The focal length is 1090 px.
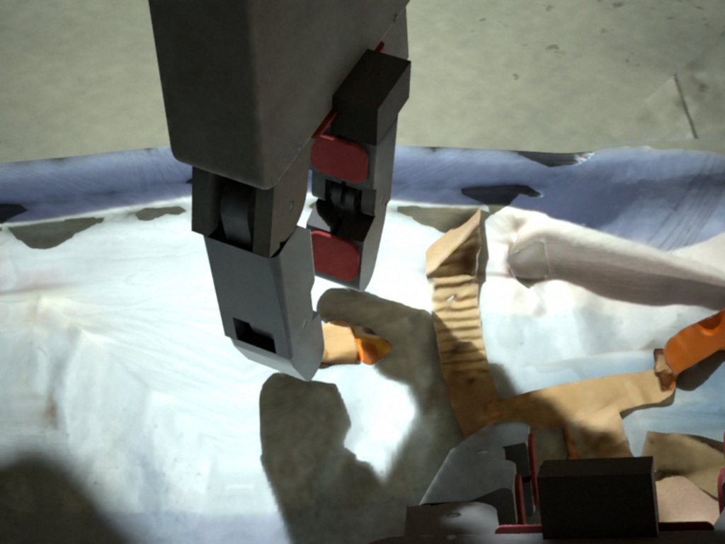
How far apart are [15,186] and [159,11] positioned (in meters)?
0.377

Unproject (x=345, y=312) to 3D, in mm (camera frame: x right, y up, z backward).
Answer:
(-10, -25, -685)

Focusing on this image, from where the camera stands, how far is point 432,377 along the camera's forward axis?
654 mm

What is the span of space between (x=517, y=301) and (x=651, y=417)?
4.32 inches

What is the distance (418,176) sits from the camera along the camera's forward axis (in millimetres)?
745

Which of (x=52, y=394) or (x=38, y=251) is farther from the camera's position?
(x=38, y=251)

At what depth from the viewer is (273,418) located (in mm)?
627

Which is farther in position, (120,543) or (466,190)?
(466,190)

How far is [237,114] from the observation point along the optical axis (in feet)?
1.418

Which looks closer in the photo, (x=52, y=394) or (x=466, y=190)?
(x=52, y=394)

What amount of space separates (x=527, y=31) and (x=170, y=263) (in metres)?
0.377

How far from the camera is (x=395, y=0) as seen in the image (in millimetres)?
541

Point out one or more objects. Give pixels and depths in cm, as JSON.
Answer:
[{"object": "tan card strip", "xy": [537, 406], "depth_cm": 63.6}, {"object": "wavy-patterned card strip", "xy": [464, 244], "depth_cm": 69.8}]

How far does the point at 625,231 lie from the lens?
2.297 ft

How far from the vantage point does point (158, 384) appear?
0.649m

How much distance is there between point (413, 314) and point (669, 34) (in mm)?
382

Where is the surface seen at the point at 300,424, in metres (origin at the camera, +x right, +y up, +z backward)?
(-0.035, -0.087, -0.623)

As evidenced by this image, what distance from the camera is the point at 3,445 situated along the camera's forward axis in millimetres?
620
